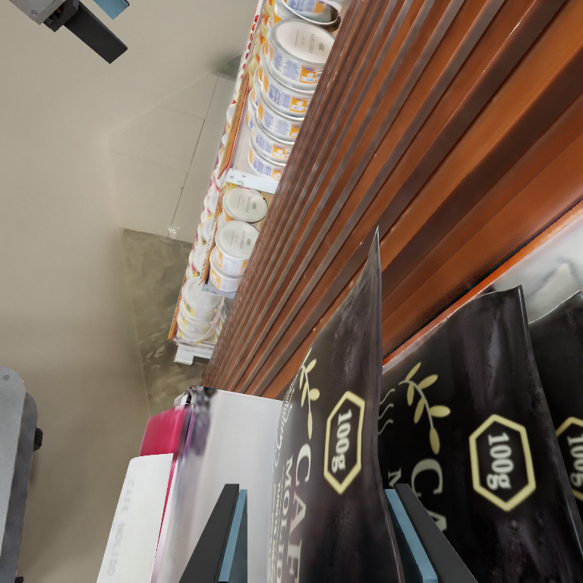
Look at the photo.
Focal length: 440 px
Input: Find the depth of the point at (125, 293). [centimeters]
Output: 161.5 centimeters.
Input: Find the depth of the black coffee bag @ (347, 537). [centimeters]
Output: 9.9 centimeters.
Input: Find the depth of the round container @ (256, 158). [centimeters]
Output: 80.7 centimeters.
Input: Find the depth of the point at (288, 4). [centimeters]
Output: 70.6 centimeters.
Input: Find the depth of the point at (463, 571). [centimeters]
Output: 8.9 centimeters.
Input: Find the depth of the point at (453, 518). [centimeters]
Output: 12.7 centimeters.
